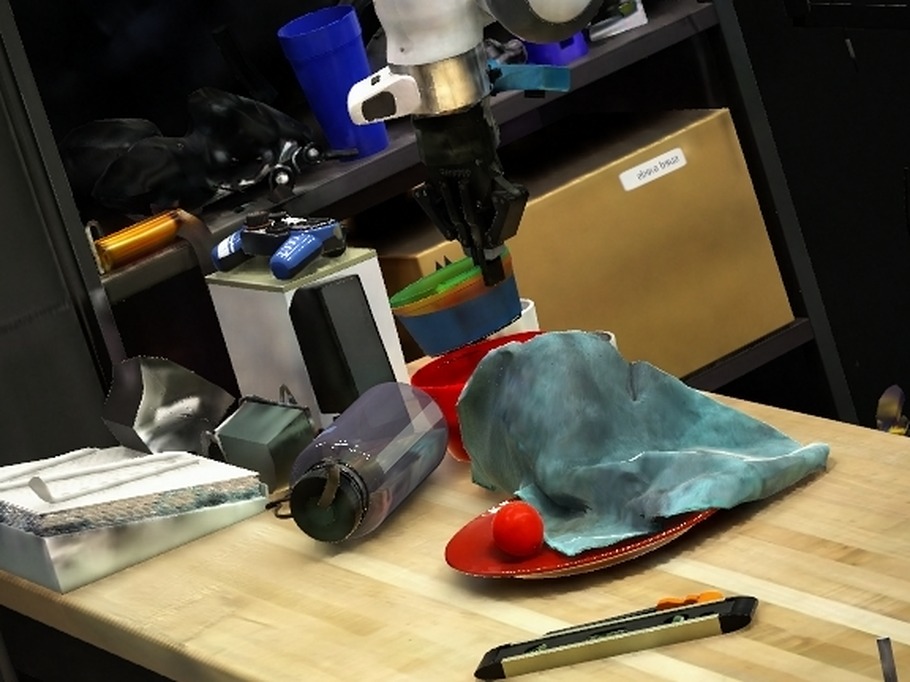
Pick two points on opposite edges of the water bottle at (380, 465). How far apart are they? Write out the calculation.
True span ≈ 9.5 cm
Edge pixels: (335, 420), (410, 494)
Span in pixels = sqrt((410 - 335)^2 + (494 - 420)^2) = 105 px
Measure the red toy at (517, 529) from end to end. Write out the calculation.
True span ≈ 4.5 cm
Edge pixels: (517, 502), (517, 555)
Span in pixels = 555 - 502 = 53 px
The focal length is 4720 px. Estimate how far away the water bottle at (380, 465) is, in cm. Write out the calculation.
Distance = focal length * true span / span in pixels = 4720 * 9.5 / 105 = 427.0 cm
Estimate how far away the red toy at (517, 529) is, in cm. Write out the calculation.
Distance = focal length * true span / span in pixels = 4720 * 4.5 / 53 = 400.8 cm
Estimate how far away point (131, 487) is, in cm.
435.5
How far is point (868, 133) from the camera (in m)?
5.41
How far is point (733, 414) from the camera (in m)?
4.08
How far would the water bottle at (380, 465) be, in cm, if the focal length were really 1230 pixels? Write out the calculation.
Distance = focal length * true span / span in pixels = 1230 * 9.5 / 105 = 111.3 cm
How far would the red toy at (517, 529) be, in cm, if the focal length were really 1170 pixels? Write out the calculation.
Distance = focal length * true span / span in pixels = 1170 * 4.5 / 53 = 99.3 cm
